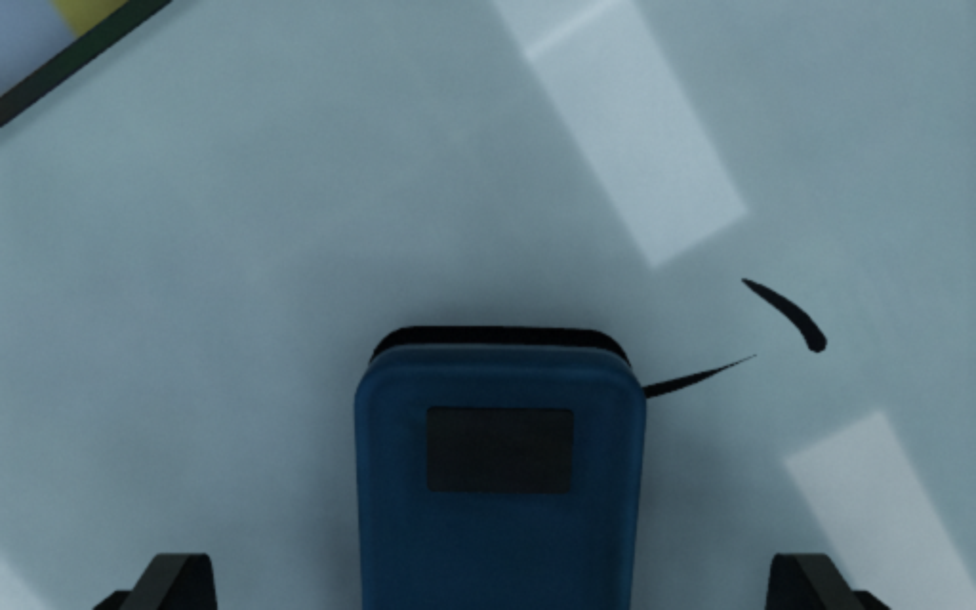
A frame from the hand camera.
For the surface at <347, 284>, what's the left/right correction for the gripper, in m? Roughly is fine.
=> 0.03 to the left
On the wrist camera, does the arm need to shift up or down to be pointed dead at the surface at <347, 284>?
=> up
If the gripper were to line up with the surface at <563, 548>, would it shift left or right?
=> right
